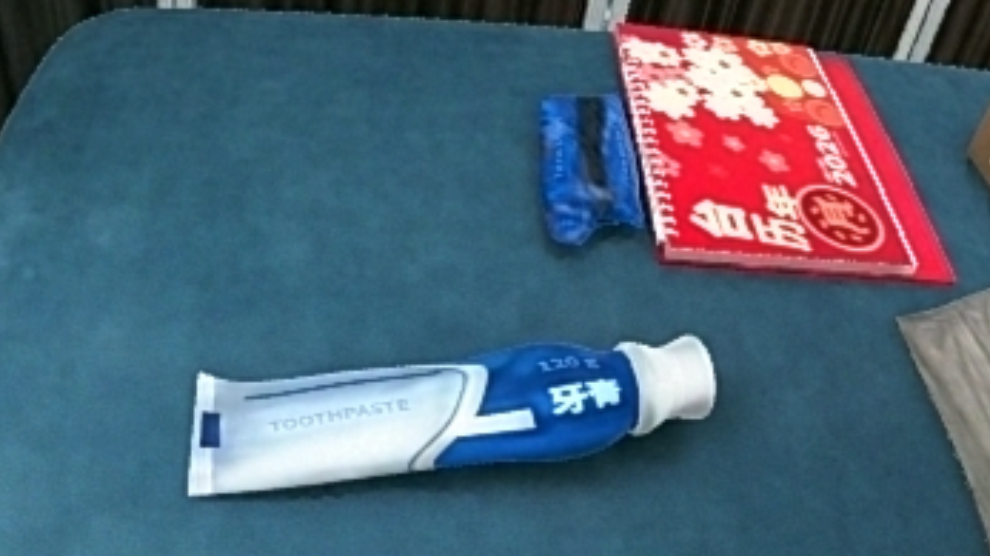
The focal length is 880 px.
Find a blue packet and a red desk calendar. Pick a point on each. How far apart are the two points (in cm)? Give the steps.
Blue packet: pixel (580, 201), depth ≈ 41.4 cm
Red desk calendar: pixel (777, 158), depth ≈ 46.2 cm
Gap across the image ≈ 12.3 cm
Depth gap = 46.2 - 41.4 = 4.8 cm
Total distance = √(gap across the image² + depth gap²) = √(12.3² + 4.8²) = 13.2 cm
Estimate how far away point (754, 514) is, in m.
0.31
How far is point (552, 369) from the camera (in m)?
0.31
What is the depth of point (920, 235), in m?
0.43
